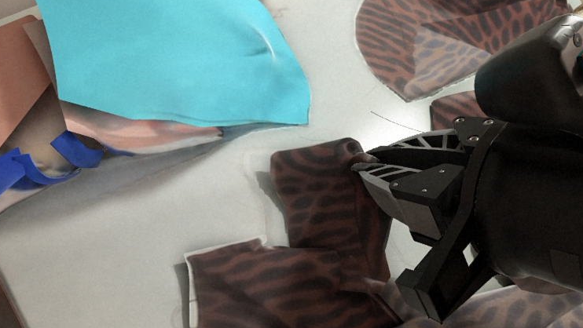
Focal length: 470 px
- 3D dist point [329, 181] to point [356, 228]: 1.4 in
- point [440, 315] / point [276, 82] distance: 8.2 in
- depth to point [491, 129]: 8.0 in
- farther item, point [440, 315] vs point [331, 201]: Point [331, 201]
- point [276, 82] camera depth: 13.7 in
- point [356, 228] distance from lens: 12.0 in
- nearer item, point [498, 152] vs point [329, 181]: Point [498, 152]
